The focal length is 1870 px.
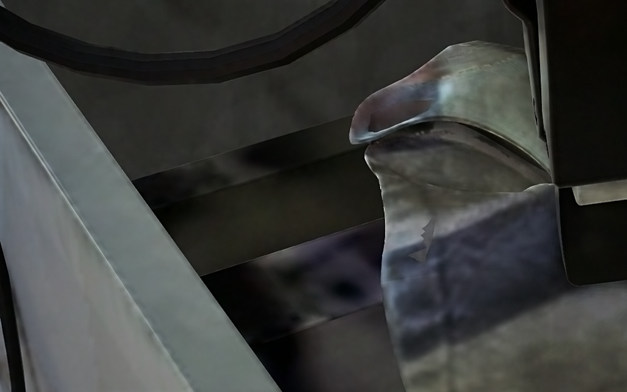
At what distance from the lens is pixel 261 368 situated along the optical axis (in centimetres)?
36.1

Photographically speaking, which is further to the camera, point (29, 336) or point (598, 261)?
point (29, 336)

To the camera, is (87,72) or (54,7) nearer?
(87,72)

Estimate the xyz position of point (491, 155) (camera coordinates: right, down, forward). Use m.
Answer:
(0.039, -0.009, 0.404)

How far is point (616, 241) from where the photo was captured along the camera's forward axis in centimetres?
37.0

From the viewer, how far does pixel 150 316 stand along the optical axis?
1.233 ft

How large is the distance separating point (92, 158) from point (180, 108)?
1.206 feet

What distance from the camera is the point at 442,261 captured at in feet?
1.268

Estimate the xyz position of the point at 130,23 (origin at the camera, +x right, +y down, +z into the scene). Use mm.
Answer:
(-74, -70, 760)

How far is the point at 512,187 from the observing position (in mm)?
400

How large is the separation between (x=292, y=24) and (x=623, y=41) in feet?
0.237

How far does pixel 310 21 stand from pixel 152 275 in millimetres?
148

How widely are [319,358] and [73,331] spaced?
60mm

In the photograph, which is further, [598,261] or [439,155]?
[439,155]

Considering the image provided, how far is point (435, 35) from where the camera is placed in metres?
0.831

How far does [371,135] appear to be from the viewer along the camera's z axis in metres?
0.397

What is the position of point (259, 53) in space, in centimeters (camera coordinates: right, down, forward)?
(-0.7, -1.9, 25.4)

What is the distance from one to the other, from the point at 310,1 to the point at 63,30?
0.110 m

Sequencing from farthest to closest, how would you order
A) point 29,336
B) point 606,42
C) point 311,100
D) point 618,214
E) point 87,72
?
1. point 311,100
2. point 29,336
3. point 618,214
4. point 606,42
5. point 87,72

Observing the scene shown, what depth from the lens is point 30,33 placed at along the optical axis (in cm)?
28.0

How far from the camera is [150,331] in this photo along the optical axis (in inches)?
14.68

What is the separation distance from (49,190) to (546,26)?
0.530 ft

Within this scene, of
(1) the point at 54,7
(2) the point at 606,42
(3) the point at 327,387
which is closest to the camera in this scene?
(2) the point at 606,42
